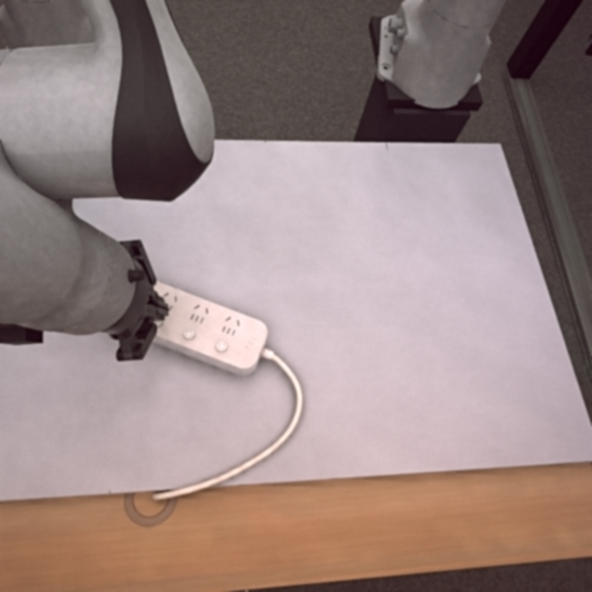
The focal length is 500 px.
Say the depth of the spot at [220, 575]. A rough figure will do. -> Depth: 55 centimeters.
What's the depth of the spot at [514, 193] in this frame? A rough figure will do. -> It's roughly 80 centimeters from the lens.
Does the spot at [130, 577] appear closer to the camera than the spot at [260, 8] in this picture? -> Yep.
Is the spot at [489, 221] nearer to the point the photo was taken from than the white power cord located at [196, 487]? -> Nope.
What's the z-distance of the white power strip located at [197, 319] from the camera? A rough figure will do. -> Around 62 centimeters.
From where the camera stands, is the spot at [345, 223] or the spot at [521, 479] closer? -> The spot at [521, 479] is in front.
